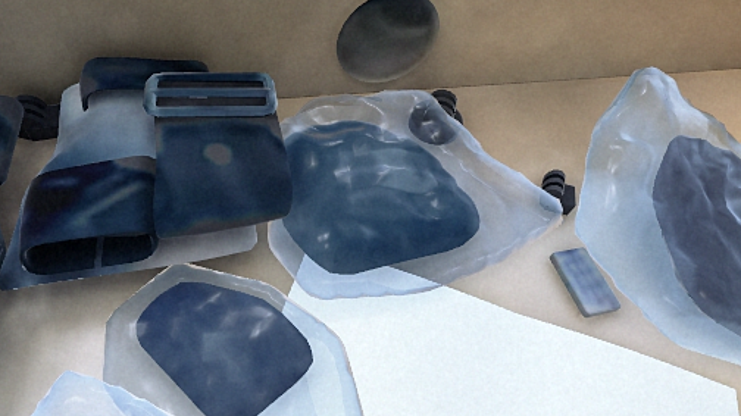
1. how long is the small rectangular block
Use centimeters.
3.4 cm
